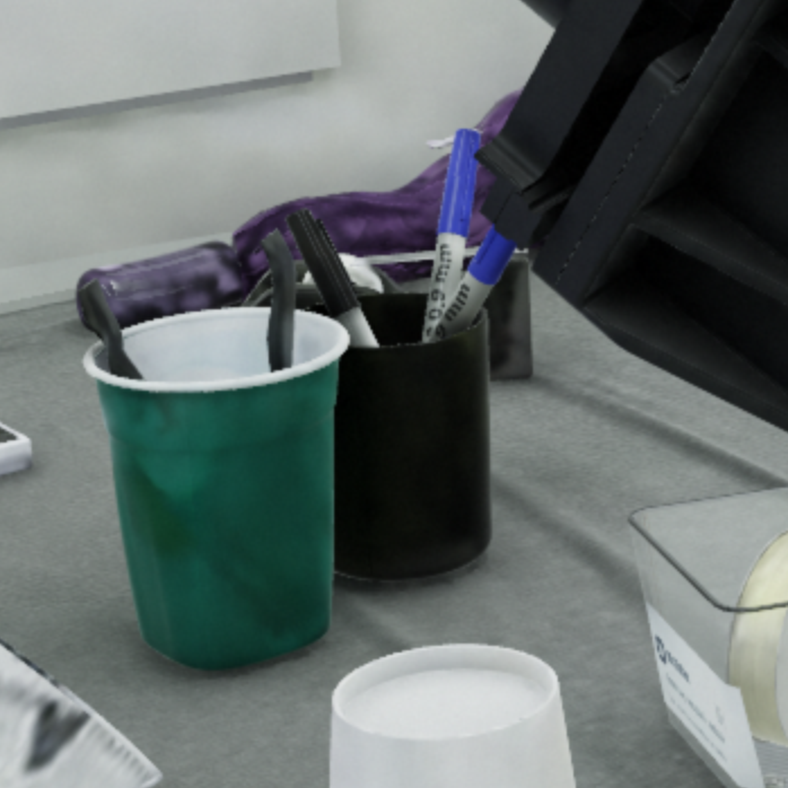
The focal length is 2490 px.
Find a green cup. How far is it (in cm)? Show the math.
Position in the image: (244, 509)
Opposite edges: (207, 309), (279, 656)
Size in the image = √((279 - 207)² + (656 - 309)²) = 354 px
True size ≈ 14.3 cm
Distance = focal length × true size / size in the image = 2490 × 14.3 / 354 = 100.6 cm
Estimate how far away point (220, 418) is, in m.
0.912
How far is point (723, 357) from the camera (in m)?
0.427
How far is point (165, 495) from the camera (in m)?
0.925
